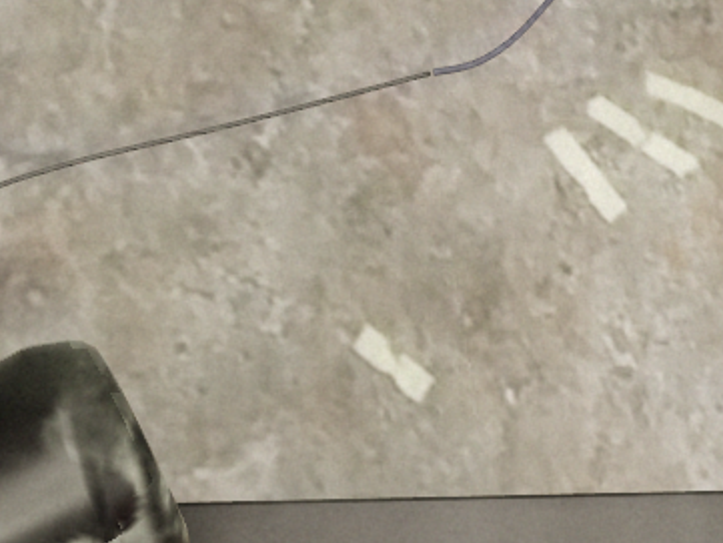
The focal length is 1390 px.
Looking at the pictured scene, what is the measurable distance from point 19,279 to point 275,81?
0.30 meters

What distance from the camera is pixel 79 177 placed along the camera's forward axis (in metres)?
1.23

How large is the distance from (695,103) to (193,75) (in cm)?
46.7

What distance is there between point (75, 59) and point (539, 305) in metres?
0.49

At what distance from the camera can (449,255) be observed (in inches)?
46.87

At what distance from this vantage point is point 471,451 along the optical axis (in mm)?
1095

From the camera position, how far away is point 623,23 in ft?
4.36

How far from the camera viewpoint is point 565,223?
47.53 inches

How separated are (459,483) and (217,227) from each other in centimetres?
31.2

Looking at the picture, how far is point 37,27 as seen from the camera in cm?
132.4

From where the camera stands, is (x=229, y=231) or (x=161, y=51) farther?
(x=161, y=51)

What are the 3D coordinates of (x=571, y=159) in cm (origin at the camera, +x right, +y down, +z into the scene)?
(19.0, -10.1, 124.3)

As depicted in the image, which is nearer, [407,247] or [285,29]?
[407,247]

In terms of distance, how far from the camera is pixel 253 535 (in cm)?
28.3

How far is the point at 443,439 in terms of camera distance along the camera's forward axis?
110.1 centimetres

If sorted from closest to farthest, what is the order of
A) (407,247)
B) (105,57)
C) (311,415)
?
(311,415)
(407,247)
(105,57)

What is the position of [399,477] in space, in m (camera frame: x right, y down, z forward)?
(0.030, 0.161, 1.084)

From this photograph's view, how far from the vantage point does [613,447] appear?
1.10 meters

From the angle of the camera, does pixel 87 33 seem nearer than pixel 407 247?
No

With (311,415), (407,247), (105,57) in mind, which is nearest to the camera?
(311,415)

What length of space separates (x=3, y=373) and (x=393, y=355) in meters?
0.90

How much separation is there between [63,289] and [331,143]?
26.8 centimetres

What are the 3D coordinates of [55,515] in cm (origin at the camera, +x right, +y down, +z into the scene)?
(-5.1, 4.1, 23.5)
